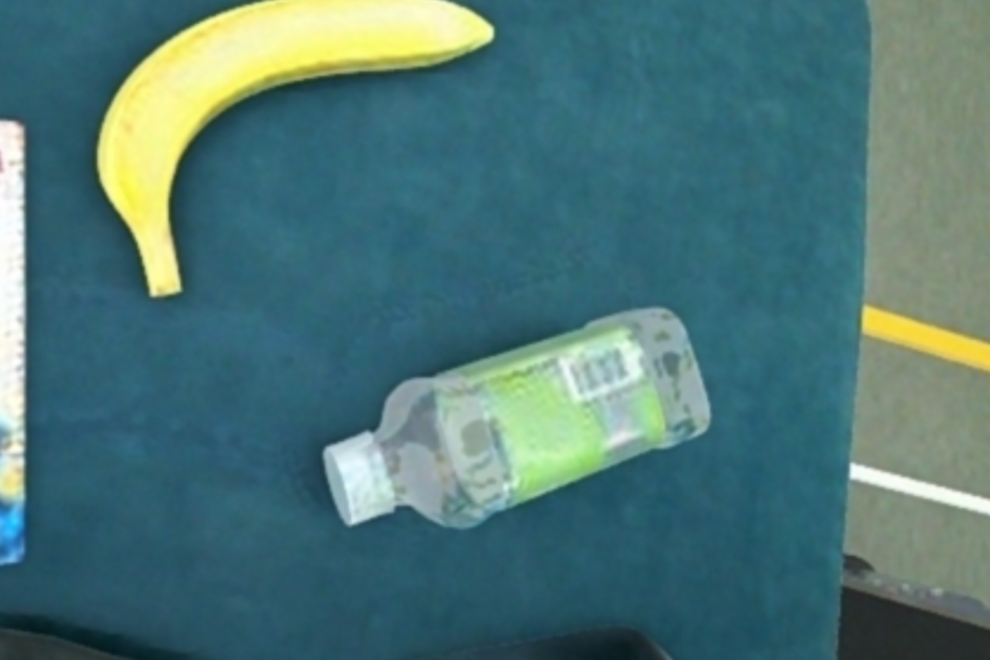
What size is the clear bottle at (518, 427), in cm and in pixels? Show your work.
Physical size: about 13.8 cm
Edges: (389, 469), (698, 370)
Size in the image = sqrt((698 - 389)^2 + (469 - 370)^2) = 324 px
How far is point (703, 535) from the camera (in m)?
0.403
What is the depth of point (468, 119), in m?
0.404
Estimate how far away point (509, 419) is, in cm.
32.5
